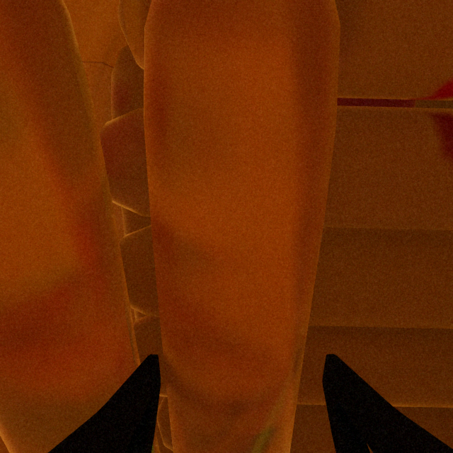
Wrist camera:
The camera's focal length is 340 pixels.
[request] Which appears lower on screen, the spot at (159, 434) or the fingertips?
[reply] In the picture, the spot at (159, 434) appears lower than the fingertips.
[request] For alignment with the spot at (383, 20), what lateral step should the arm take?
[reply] Centering the tool tip on the spot at (383, 20) calls for a sideways translation of 42 millimetres to the right.
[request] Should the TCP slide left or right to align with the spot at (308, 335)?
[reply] Horizontally, the spot at (308, 335) is offset from the gripper to the right.
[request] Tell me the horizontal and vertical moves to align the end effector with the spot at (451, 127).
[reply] In the plane perpendicular to the gripper's axis, the tool must move to align with the spot at (451, 127) by 79 millimetres to the right and 77 millimetres up.
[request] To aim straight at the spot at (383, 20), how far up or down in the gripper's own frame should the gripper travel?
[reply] In the tool frame, the up-or-down offset from the tool line to the spot at (383, 20) is 110 millimetres up.
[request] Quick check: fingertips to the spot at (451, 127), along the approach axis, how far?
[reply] The axial distance from the jaws to the spot at (451, 127) is 42 millimetres.
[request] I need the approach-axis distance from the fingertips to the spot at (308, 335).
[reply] Looking down the gripper's axis, the fingertips are behind the spot at (308, 335) by 48 millimetres.
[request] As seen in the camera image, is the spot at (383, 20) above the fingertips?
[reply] Yes.
